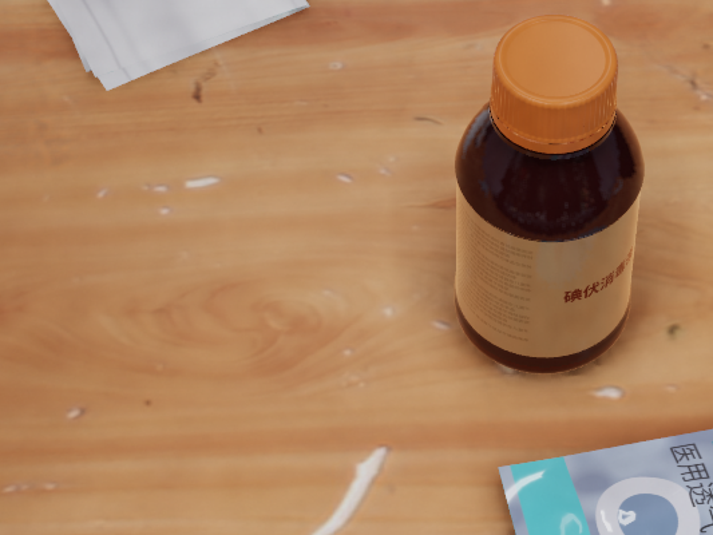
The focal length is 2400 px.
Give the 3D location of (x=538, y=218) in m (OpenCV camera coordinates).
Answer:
(0.042, -0.011, 0.555)

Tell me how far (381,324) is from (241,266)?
41 mm

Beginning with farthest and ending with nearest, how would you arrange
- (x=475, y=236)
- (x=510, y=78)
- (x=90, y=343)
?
(x=90, y=343)
(x=475, y=236)
(x=510, y=78)

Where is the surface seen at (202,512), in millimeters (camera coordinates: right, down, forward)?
(-38, 60, 586)

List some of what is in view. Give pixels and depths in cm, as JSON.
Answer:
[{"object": "brown bottle", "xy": [581, 213], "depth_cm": 55.5}]

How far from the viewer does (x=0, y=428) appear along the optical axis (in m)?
0.602

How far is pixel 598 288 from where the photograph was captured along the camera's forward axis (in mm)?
580

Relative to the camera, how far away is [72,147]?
2.151 ft

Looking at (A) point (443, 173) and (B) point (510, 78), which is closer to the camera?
(B) point (510, 78)

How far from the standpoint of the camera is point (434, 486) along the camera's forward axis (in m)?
0.588

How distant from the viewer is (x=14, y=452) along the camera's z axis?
59.7 cm

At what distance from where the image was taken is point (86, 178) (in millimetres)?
649

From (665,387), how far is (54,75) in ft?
0.639

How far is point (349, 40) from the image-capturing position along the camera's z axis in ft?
2.220

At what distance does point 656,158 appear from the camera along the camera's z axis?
648 mm

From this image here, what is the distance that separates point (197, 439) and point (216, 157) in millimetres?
91

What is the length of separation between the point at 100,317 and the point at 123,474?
0.159 feet
